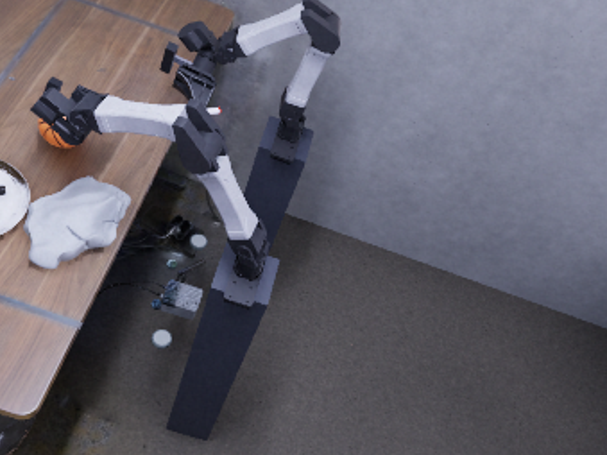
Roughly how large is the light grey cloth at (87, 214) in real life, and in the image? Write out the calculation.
Real span: about 25.3 cm
Edges: (30, 239), (129, 197)
Apparent span = sqrt((129 - 30)^2 + (239 - 197)^2) = 108 px
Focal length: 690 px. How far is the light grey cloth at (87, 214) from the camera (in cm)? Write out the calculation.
Depth = focal length * real span / apparent span = 690 * 25.3 / 108 = 161.6 cm
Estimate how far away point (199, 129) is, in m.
1.397
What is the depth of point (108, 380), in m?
2.287
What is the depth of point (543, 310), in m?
3.048
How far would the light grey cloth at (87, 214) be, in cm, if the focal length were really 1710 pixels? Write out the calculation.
Depth = focal length * real span / apparent span = 1710 * 25.3 / 108 = 400.6 cm
